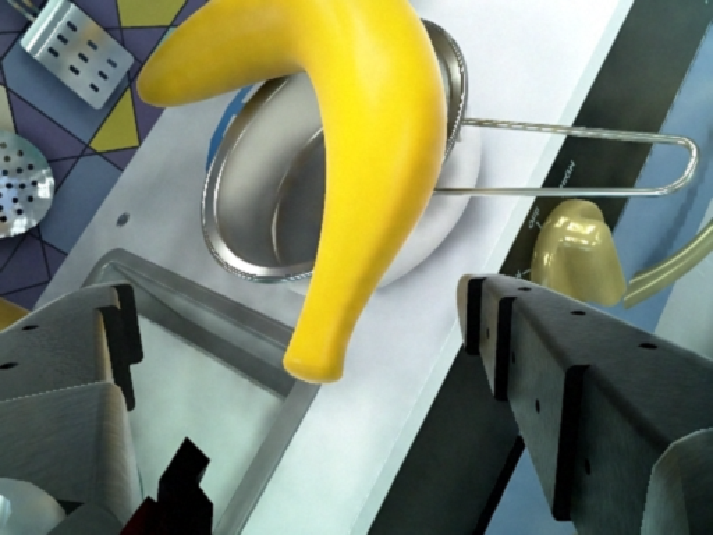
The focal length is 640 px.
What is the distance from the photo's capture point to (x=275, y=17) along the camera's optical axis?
192mm

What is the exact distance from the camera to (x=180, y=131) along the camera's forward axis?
32.1 centimetres

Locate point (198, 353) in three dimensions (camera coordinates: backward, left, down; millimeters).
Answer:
(-244, 61, 33)

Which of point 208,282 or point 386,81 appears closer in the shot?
point 386,81

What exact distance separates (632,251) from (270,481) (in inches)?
6.63

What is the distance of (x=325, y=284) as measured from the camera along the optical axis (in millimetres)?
141

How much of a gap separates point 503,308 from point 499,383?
0.033 ft

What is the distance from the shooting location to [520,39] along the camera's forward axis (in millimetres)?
217

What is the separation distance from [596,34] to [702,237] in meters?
0.104

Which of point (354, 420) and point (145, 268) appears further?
point (145, 268)

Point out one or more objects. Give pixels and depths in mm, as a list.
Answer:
- ripe banana (385, 57): 152 mm
- stove knob (577, 258): 196 mm
- silver slotted spatula (57, 20): 282 mm

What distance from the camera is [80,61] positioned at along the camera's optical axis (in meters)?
0.292

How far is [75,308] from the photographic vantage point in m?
0.073

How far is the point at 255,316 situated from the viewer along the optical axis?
219 mm

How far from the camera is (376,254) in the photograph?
0.142m

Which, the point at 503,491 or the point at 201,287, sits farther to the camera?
the point at 201,287

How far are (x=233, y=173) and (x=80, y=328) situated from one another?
6.67 inches

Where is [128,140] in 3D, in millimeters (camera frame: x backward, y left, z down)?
(-333, 119, -67)
